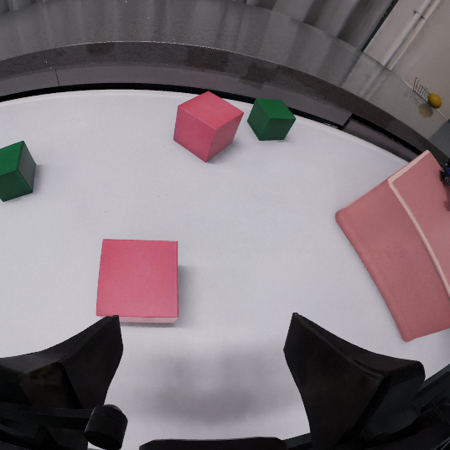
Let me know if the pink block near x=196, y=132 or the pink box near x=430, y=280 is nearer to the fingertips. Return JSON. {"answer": "pink block"}
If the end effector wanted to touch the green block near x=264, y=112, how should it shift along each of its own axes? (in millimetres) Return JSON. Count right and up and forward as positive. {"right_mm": 91, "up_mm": 179, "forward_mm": 235}
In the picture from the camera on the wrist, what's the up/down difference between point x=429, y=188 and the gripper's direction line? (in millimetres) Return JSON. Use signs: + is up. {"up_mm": 92}
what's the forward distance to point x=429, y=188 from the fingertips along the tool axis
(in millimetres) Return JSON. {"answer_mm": 147}
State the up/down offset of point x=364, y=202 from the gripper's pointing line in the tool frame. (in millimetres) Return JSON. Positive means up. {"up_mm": 59}
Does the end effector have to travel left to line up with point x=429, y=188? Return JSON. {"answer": false}
